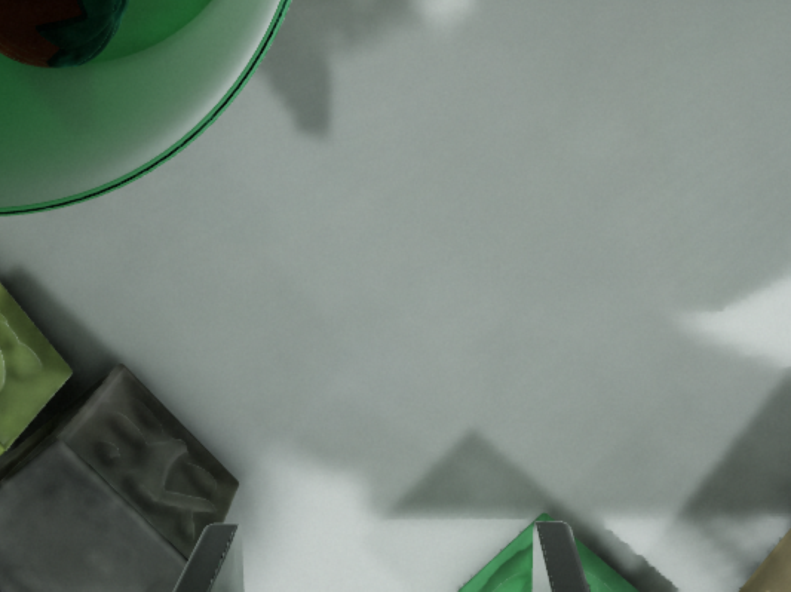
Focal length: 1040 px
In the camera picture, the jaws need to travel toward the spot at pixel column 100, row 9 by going up.
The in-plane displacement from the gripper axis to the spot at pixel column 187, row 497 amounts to 62 mm left and 26 mm down.
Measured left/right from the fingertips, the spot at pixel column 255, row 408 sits 47 mm left.
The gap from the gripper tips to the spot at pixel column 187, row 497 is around 113 mm.
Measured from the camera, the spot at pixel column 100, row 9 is 251 mm away.
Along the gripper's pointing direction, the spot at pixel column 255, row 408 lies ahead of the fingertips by 120 mm.
